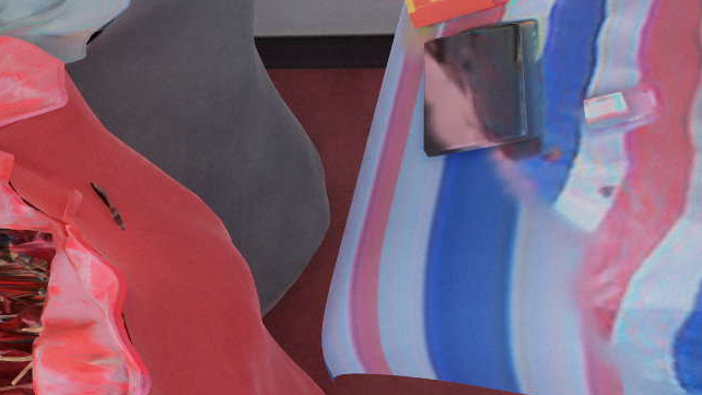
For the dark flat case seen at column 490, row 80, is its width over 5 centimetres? Yes
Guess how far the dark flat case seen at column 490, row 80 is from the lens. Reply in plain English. About 96.7 centimetres from the camera.
